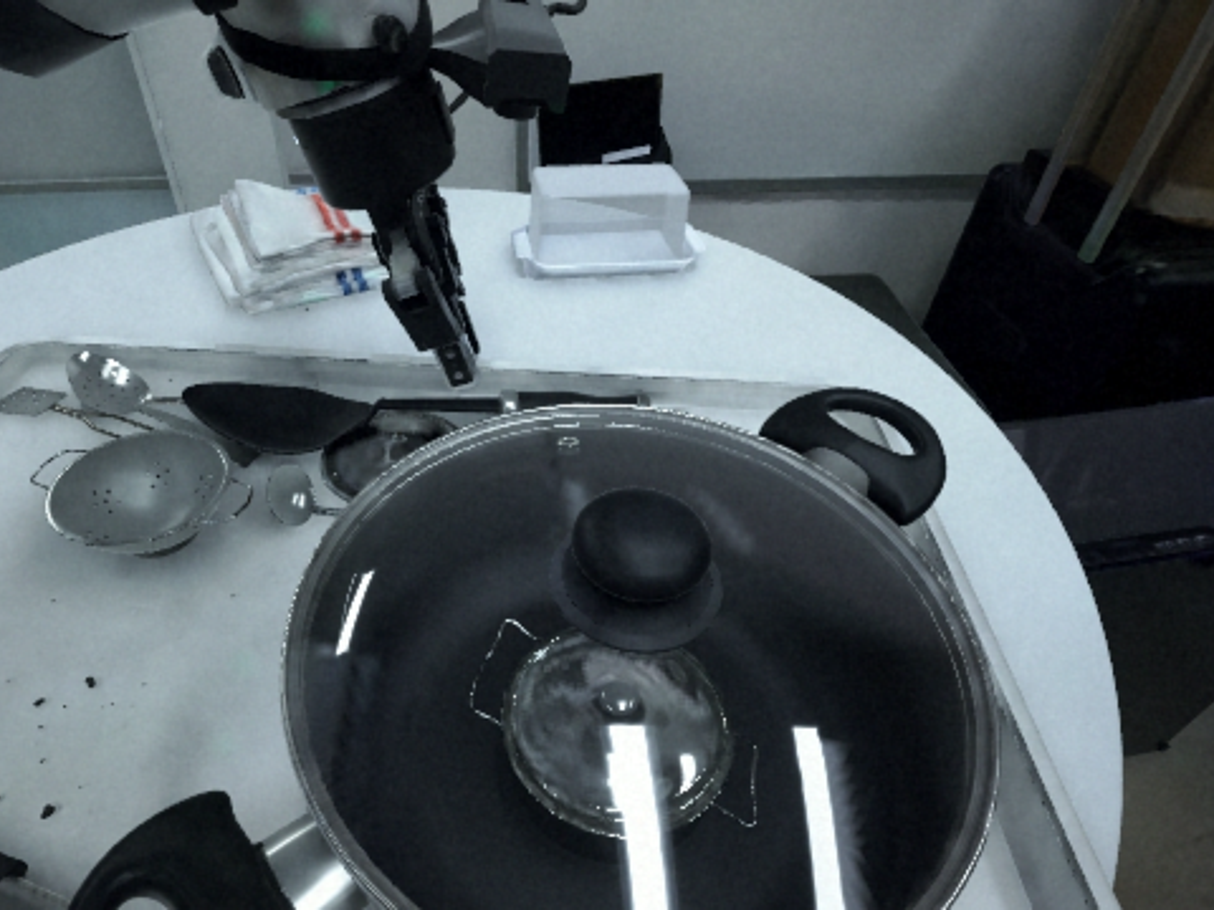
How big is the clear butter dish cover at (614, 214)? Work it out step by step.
Physical span: about 14.0 cm
Edge pixels: (531, 214), (687, 214)
Apparent span = 687 - 531 = 156 px
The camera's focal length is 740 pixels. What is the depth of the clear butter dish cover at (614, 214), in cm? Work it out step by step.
Distance from the camera = focal length * physical span / apparent span = 740 * 14.0 / 156 = 66.4 cm
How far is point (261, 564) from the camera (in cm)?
42.5
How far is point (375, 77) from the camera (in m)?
0.321
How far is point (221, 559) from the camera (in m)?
0.427
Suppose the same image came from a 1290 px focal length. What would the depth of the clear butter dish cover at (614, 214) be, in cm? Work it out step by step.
Distance from the camera = focal length * physical span / apparent span = 1290 * 14.0 / 156 = 115.8 cm
